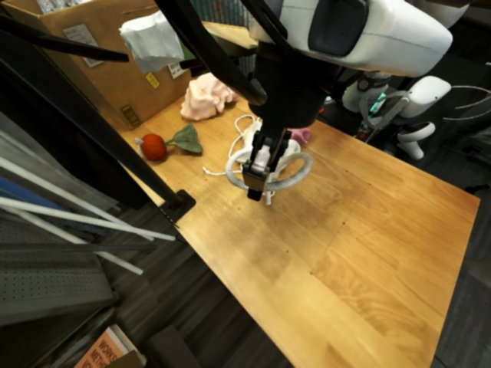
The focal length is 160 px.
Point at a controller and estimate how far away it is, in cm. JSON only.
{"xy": [411, 143], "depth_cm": 62.2}
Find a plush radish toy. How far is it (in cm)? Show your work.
Position in the image: (151, 148)
Edges: (139, 152), (197, 137)
Apparent span = sqrt((197 - 139)**2 + (152 - 137)**2) = 60 px
True span ~ 18.3 cm
Depth = focal length * true span / apparent span = 160 * 18.3 / 60 = 48.8 cm
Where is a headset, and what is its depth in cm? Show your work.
Position in the image: (409, 106)
Edges: (403, 90), (413, 120)
Apparent span = sqrt((413 - 403)**2 + (120 - 90)**2) = 32 px
True span ~ 12.2 cm
Depth = focal length * true span / apparent span = 160 * 12.2 / 32 = 61.0 cm
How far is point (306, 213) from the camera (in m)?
0.432
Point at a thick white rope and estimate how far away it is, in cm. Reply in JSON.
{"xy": [304, 156], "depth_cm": 28.0}
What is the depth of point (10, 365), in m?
0.697
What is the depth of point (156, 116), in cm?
65.7
